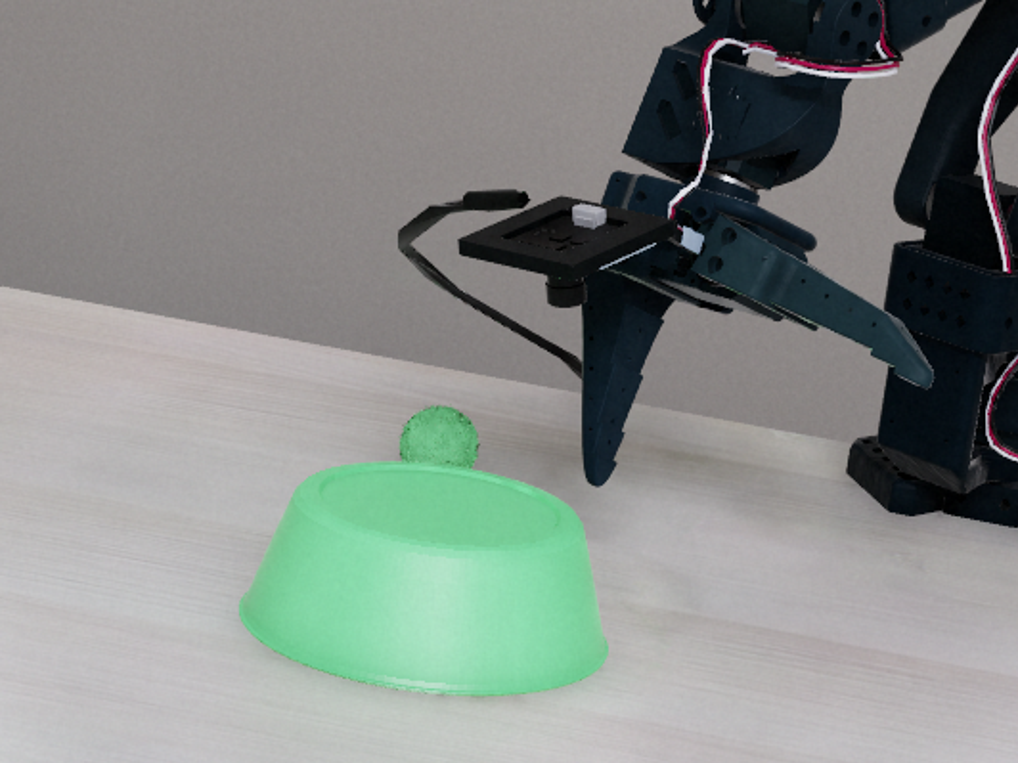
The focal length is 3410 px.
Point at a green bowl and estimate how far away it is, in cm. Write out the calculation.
Pixel: (408, 616)
Endpoints: (262, 559), (596, 597)
Size in the image = √((596 - 262)² + (597 - 559)²) = 336 px
Real size ≈ 10.2 cm
Depth = focal length × real size / size in the image = 3410 × 10.2 / 336 = 103.5 cm
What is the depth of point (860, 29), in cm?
109.1
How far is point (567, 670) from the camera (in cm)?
102.4
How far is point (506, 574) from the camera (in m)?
1.008
